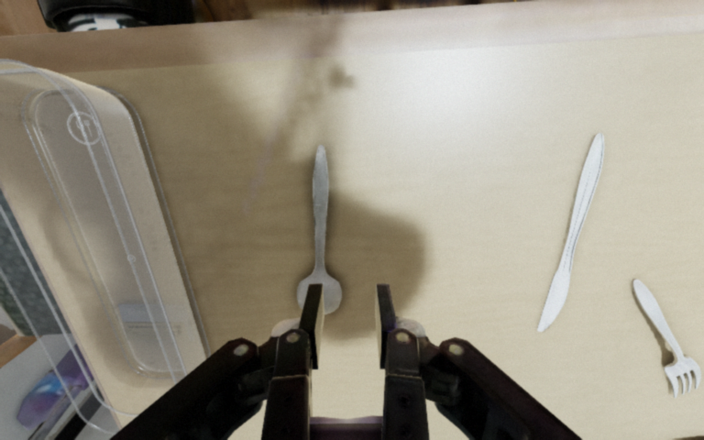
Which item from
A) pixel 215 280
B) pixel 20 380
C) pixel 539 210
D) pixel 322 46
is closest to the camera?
pixel 322 46

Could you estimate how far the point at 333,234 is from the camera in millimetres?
222

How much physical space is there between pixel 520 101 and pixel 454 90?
44 millimetres

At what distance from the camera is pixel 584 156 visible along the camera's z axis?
7.94 inches

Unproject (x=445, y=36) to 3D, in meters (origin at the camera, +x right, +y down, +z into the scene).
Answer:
(0.057, -0.112, 0.178)

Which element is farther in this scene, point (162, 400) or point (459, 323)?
point (459, 323)

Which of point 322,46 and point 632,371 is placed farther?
point 632,371

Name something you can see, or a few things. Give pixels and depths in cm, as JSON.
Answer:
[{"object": "plastic knife", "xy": [598, 141], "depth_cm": 19.6}, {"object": "white plastic spoon", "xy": [319, 200], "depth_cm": 20.5}, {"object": "white plastic fork", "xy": [676, 368], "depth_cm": 26.6}]

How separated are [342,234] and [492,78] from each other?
0.144 meters

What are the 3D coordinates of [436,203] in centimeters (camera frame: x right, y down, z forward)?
(6.2, -1.2, 21.4)

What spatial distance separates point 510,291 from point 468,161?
116 mm

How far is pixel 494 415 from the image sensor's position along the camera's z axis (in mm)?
89

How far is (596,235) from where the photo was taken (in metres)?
0.222

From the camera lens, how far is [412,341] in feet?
0.363

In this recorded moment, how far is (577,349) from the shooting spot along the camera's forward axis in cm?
26.2

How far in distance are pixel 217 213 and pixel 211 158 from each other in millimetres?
40

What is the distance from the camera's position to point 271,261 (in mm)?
230

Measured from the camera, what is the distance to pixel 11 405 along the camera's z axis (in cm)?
74.1
